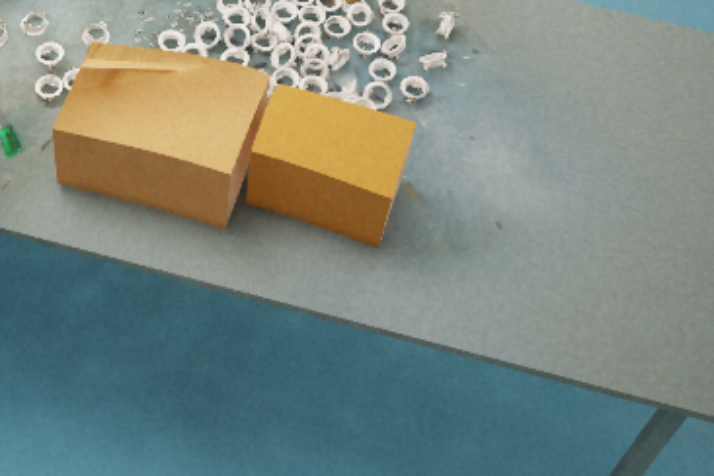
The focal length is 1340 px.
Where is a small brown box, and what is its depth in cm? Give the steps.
Location: (332, 141)
Endpoints: (255, 138), (399, 186)
Apparent size = √((399 - 255)² + (186 - 138)²) = 152 px
Physical size ≈ 29.9 cm
Distance = focal length · physical size / apparent size = 1340 · 29.9 / 152 = 263.6 cm
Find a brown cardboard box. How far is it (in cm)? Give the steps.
Location: (160, 125)
Endpoints: (136, 202), (178, 51)
Apparent size = √((178 - 136)² + (202 - 51)²) = 157 px
Physical size ≈ 32.6 cm
Distance = focal length · physical size / apparent size = 1340 · 32.6 / 157 = 278.2 cm
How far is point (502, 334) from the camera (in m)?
2.650
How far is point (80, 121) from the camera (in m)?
2.683
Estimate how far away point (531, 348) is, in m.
2.635
